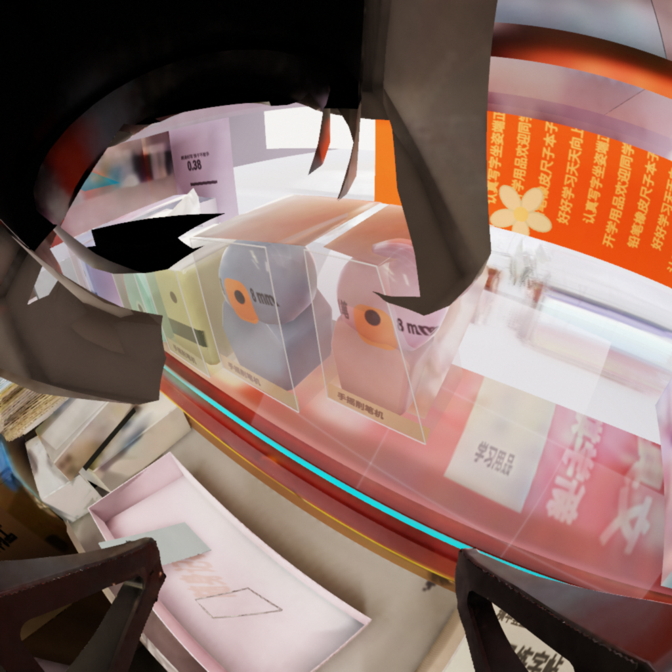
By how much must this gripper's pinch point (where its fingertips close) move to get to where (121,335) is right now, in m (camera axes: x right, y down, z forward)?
(-0.002, -0.069, -0.066)

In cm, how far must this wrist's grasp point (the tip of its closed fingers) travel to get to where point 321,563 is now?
36.9

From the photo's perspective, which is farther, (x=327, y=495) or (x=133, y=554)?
(x=327, y=495)

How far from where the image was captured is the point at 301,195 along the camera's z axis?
271 mm

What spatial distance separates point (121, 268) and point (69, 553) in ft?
2.445

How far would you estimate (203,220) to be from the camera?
0.052 feet

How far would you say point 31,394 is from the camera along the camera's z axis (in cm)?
38.8

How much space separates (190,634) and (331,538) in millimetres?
234

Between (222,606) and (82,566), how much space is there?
399 mm

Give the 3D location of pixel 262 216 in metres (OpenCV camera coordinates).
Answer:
(-0.051, -0.083, 0.222)

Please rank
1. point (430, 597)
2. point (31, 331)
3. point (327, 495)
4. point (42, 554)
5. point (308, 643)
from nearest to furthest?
point (31, 331) < point (327, 495) < point (308, 643) < point (430, 597) < point (42, 554)

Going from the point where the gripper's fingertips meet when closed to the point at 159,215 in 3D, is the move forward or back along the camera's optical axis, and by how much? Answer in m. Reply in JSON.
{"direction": "forward", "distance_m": 0.243}

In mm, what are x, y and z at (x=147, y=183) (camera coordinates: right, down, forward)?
(-470, -381, 702)

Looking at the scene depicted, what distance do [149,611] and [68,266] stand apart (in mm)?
445

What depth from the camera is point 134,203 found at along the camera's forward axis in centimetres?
69.2

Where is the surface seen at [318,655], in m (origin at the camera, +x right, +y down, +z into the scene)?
(-0.020, 0.368, 0.269)

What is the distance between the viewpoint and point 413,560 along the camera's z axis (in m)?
0.173

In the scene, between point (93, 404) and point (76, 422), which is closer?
point (76, 422)

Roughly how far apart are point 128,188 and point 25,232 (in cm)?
88.6

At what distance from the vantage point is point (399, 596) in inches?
13.07

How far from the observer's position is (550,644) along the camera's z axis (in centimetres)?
3.3

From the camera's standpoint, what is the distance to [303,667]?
0.840ft

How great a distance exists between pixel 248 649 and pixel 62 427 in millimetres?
403

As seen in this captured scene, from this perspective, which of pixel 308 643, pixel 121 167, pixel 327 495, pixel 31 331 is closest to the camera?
pixel 31 331

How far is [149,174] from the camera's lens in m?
0.681

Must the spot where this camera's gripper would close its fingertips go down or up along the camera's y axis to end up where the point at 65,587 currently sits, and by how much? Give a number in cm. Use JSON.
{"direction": "up", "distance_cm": 1.7}
